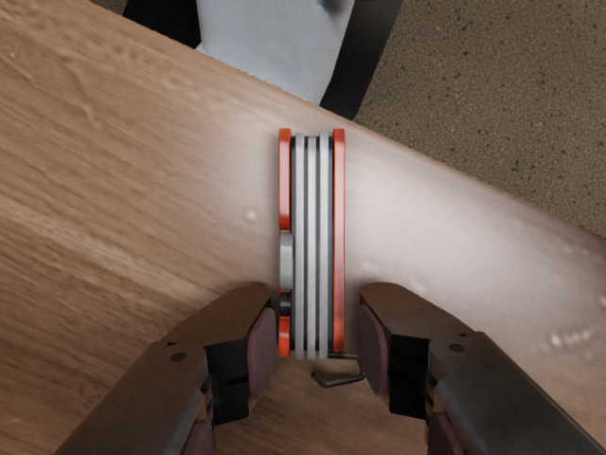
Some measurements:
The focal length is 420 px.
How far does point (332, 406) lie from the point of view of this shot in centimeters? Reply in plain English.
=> The depth of point (332, 406) is 21.4 cm.
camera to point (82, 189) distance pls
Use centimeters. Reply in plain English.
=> The distance between the lens and point (82, 189) is 21.4 cm.
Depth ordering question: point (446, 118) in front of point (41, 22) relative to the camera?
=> No.
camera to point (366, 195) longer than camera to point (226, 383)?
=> Yes.
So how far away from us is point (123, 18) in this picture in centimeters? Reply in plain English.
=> The distance between the lens and point (123, 18) is 21.1 cm.
